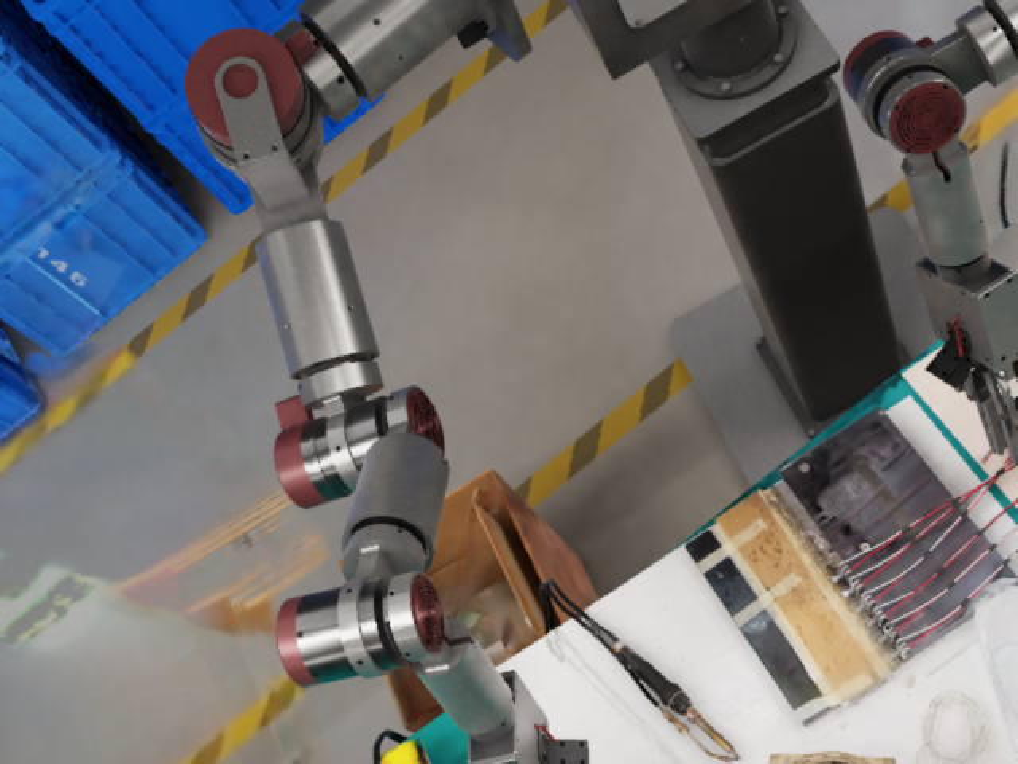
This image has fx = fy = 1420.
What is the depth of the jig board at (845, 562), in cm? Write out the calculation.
Physical size ≈ 23.0 cm
Edge pixels: (743, 636), (947, 491)
Size in pixels = √((947 − 743)² + (636 − 491)²) = 250 px
Distance from the camera = focal length × physical size / size in pixels = 1420 × 23.0 / 250 = 130.6 cm
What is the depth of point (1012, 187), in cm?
226.9
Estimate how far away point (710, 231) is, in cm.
242.3
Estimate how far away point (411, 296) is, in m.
2.578
